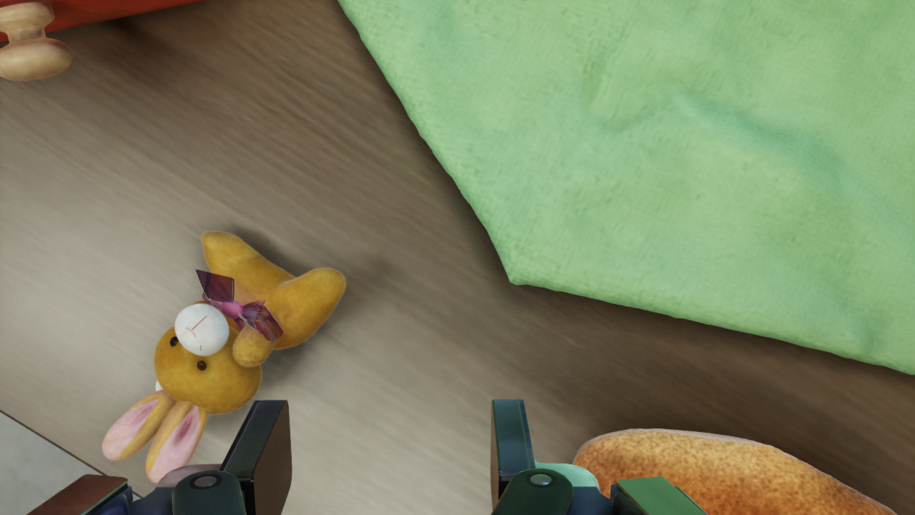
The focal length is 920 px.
In the photo, the orange bunny doll at (x=234, y=306) is found to the left of the gripper.
Counting only the direction the gripper points, the point at (x=913, y=389) is ahead of the jaw tips by 3.4 inches.
The gripper, to aim squarely at the point at (x=657, y=37), must move in the image up.
The remaining forward travel before the fingers are even with the orange bunny doll at (x=234, y=306) is 3.1 inches.
Only counting the approach direction, the point at (x=657, y=37) is forward of the fingertip plane by 4.3 inches.
Depth-wise, along the approach, the point at (x=388, y=335) lies in front of the fingers by 4.1 inches.
